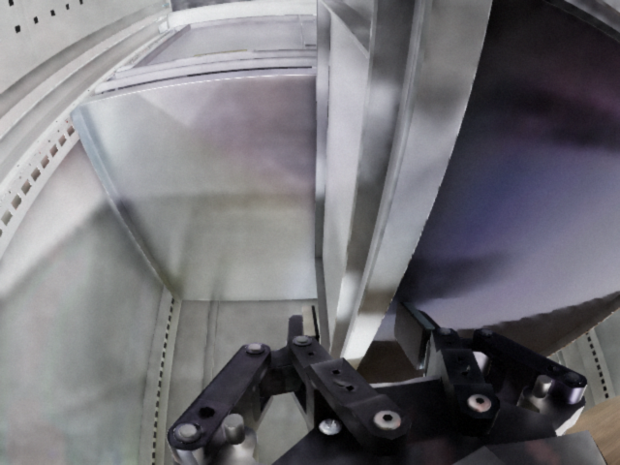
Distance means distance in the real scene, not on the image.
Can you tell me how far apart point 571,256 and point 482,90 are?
151 mm

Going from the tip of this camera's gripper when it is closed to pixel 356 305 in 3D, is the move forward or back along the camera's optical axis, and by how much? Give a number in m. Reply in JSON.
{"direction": "forward", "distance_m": 0.057}

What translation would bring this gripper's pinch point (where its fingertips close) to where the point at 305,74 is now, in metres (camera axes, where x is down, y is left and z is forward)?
(-0.251, 0.030, 0.191)

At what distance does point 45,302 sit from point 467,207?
1.632 ft

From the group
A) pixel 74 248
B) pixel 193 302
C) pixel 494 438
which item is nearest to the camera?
pixel 494 438

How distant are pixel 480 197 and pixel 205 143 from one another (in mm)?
407

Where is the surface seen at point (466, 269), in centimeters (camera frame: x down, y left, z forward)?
(1.9, -8.1, 14.2)

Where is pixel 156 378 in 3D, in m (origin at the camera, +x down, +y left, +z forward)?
(0.339, 0.357, 0.587)

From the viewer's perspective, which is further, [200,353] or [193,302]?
[193,302]

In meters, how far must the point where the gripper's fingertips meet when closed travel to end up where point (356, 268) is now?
0.034

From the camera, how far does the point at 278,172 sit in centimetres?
47.6

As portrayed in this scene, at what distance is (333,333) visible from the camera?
0.888ft

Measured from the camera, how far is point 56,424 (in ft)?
0.885

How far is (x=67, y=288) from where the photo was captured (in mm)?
366

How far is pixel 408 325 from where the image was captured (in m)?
0.141

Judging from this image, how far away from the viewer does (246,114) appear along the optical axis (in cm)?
39.3

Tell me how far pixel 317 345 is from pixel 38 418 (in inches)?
17.68

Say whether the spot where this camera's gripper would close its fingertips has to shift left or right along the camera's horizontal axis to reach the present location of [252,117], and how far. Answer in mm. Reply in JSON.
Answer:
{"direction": "left", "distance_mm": 105}

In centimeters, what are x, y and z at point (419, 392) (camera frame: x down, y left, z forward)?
(5.0, -3.4, 8.1)

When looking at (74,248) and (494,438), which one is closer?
(494,438)

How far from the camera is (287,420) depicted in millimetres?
609

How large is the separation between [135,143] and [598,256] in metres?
0.569

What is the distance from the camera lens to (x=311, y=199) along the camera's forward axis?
52.3cm

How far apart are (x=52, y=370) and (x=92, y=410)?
4.92 inches

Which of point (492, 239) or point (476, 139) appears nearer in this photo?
point (476, 139)

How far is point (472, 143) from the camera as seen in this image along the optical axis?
8.3cm

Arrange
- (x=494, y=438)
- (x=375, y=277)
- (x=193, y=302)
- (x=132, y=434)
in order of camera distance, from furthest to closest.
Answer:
(x=193, y=302)
(x=132, y=434)
(x=375, y=277)
(x=494, y=438)
